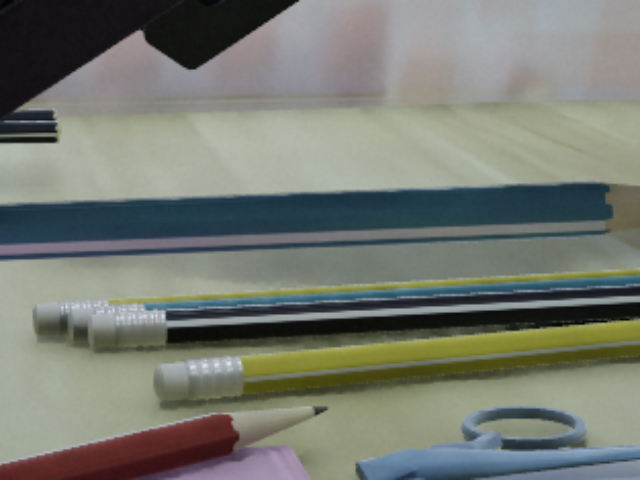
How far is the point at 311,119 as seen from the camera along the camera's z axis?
85.2 cm

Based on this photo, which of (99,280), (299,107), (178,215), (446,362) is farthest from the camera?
(299,107)

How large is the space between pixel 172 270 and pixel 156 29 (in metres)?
0.06

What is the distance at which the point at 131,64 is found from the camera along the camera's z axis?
2.864ft

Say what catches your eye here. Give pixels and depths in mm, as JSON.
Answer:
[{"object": "black pencil", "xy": [375, 313], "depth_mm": 451}, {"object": "teal pencil", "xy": [107, 223], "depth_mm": 264}]

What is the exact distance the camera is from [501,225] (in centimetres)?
27.1

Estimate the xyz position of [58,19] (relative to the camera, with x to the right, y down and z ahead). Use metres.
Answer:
(-0.029, -0.024, 0.245)

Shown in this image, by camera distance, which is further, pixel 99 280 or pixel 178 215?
pixel 99 280

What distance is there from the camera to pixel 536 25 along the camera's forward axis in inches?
35.02

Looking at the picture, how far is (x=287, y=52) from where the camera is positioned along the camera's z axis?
879mm

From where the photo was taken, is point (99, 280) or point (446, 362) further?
point (99, 280)

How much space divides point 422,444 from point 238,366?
0.152 feet

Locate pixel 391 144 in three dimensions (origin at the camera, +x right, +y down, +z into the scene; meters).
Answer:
(0.025, -0.034, 0.771)

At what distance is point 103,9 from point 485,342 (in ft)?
0.61

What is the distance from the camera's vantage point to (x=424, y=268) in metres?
0.53

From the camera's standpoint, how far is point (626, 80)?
2.956ft

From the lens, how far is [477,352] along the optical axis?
1.360ft

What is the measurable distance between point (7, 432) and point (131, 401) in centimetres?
2.8
